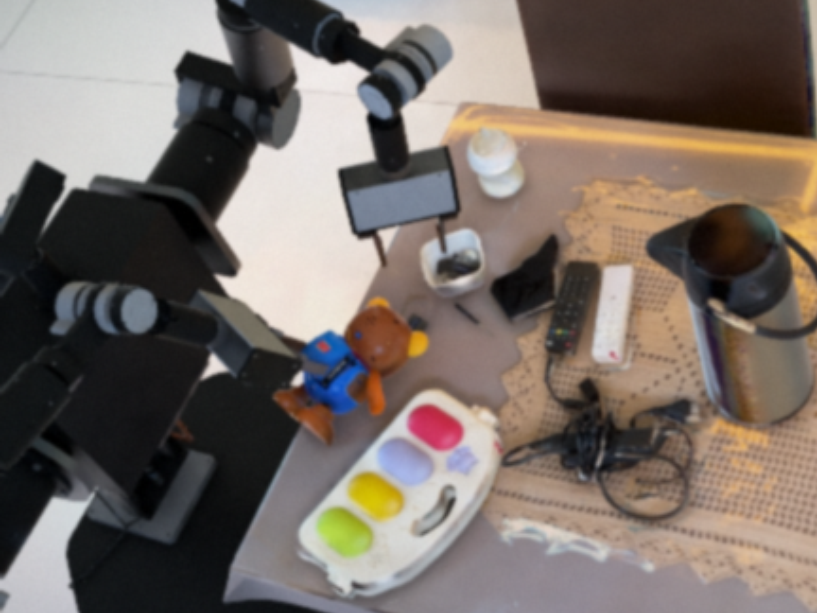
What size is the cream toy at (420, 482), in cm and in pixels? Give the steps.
Actual span: about 29.6 cm
Edges: (331, 585), (486, 408)
Span in the image = sqrt((486 - 331)^2 + (585 - 408)^2) = 235 px
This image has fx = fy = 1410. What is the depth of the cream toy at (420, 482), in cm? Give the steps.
Depth = focal length * actual span / span in the image = 1410 * 29.6 / 235 = 177.6 cm
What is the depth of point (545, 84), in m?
2.242
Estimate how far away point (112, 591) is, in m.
2.406
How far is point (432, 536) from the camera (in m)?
1.721
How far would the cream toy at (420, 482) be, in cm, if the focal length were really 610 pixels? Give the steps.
Depth = focal length * actual span / span in the image = 610 * 29.6 / 235 = 76.8 cm
